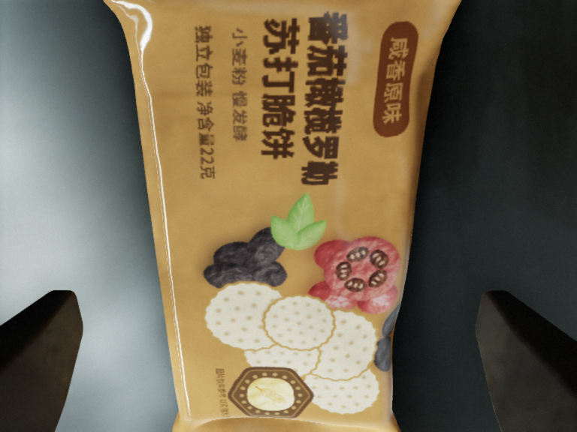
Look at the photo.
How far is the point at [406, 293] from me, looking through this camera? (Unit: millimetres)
About 141 millimetres
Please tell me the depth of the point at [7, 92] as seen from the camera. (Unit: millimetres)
About 115 millimetres
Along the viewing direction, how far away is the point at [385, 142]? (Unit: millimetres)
About 103 millimetres
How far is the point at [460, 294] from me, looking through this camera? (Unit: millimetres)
About 141 millimetres
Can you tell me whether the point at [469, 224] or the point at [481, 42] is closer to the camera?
The point at [481, 42]
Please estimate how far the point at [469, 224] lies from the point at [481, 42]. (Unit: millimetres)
About 41 millimetres
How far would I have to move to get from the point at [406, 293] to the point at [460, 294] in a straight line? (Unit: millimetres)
About 13 millimetres
